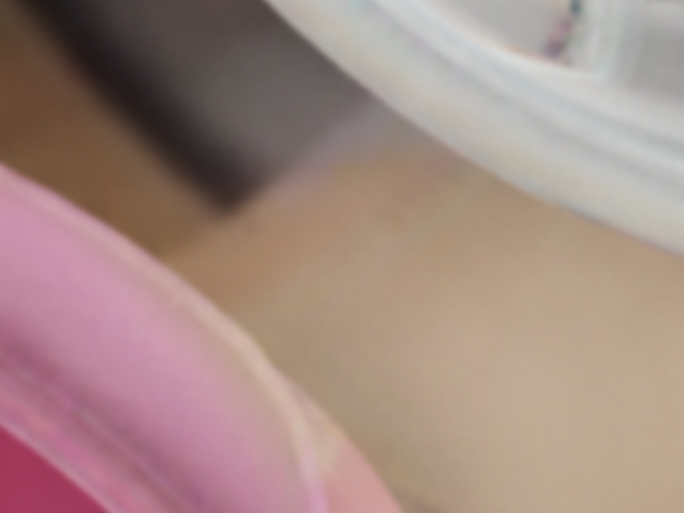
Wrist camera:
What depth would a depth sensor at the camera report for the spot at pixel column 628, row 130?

11.7 centimeters

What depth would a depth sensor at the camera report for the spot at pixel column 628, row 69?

17.4 centimeters

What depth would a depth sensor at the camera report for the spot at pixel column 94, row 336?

10.6 centimeters

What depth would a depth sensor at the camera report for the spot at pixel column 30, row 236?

10.6 centimeters

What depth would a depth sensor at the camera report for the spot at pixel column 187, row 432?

10.5 centimeters

